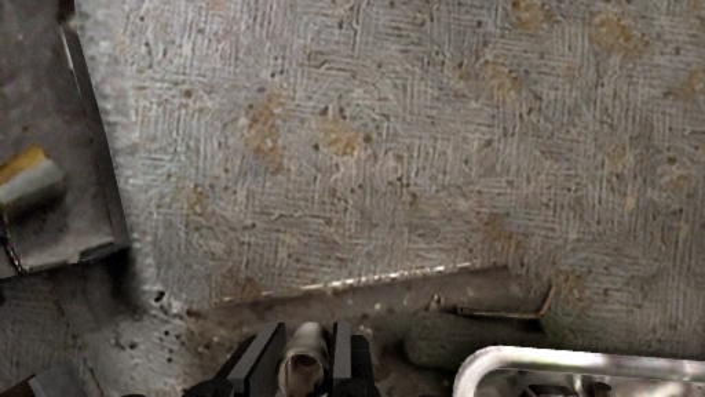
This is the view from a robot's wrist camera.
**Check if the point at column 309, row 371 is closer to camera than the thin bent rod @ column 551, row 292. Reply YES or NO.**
YES

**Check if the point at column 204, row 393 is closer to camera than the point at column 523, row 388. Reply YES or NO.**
YES

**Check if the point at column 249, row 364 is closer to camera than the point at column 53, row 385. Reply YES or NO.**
YES

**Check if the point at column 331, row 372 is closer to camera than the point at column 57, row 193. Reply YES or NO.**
YES

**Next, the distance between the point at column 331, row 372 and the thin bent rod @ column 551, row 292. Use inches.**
8.0 inches

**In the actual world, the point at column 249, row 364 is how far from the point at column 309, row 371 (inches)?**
1.4 inches

